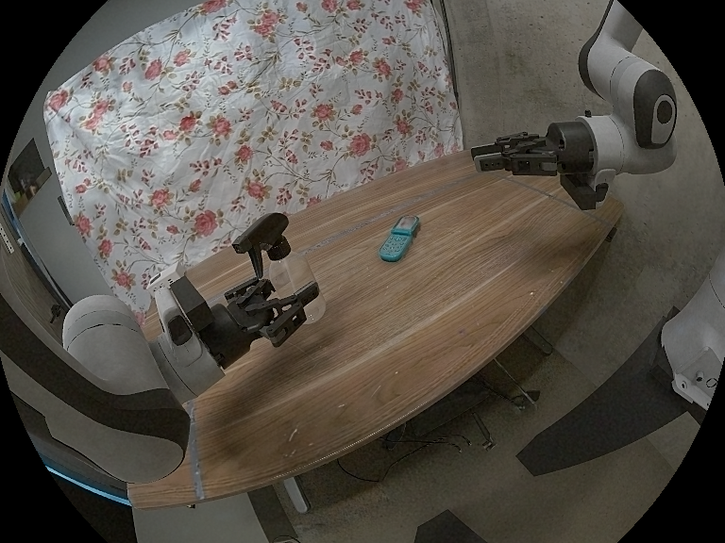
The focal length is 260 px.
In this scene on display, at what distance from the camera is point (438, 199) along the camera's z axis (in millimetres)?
705

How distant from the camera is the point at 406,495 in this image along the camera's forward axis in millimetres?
760

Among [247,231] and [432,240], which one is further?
[432,240]

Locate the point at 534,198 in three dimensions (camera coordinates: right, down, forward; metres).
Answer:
(0.505, -0.214, 0.613)

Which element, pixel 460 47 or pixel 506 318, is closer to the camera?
pixel 506 318

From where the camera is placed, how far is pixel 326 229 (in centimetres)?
70.7

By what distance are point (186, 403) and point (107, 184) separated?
73.9 cm

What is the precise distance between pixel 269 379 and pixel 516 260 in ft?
1.68

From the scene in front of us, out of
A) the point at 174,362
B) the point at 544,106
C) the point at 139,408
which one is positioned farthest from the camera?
the point at 544,106

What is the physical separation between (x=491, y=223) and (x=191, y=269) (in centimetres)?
92.5

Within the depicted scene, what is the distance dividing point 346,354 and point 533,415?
42.30 inches

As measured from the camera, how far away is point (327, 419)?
0.31 m

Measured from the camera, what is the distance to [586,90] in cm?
43.6

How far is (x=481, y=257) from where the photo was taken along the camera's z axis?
485mm

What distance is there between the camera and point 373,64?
0.70 metres

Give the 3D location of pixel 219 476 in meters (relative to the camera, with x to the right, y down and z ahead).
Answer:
(-0.212, 0.305, 0.252)

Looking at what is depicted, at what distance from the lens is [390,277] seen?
502 millimetres
